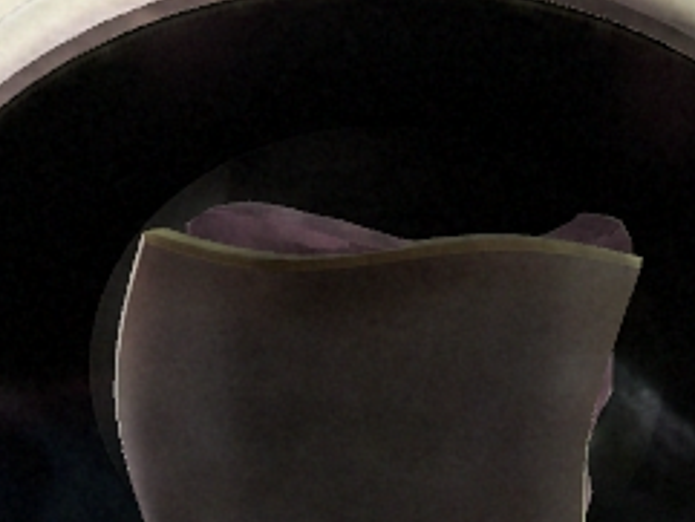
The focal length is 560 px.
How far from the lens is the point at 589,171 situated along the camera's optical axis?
91 mm

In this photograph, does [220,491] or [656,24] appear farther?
[220,491]

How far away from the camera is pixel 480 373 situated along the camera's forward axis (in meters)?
0.07

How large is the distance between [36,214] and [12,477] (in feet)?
0.20

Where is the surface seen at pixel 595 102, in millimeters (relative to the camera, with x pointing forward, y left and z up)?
(69, -34, 21)

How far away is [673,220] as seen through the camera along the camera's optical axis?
0.287 ft

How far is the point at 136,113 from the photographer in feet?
0.23

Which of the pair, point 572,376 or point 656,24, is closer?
point 656,24

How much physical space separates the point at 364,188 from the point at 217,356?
1.66 inches

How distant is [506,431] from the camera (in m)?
0.07

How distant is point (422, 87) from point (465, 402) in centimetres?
4.8

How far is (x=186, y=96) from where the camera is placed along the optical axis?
7.2 centimetres

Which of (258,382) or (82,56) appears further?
(258,382)

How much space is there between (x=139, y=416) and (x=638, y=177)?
0.289 ft

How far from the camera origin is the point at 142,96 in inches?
2.61

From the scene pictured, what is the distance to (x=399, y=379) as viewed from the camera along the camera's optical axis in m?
0.07

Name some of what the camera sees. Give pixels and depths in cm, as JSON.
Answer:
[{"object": "dark scouring sponge", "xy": [315, 399], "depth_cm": 7.5}]

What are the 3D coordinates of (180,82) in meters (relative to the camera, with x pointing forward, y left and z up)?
(0.067, 0.022, 0.022)
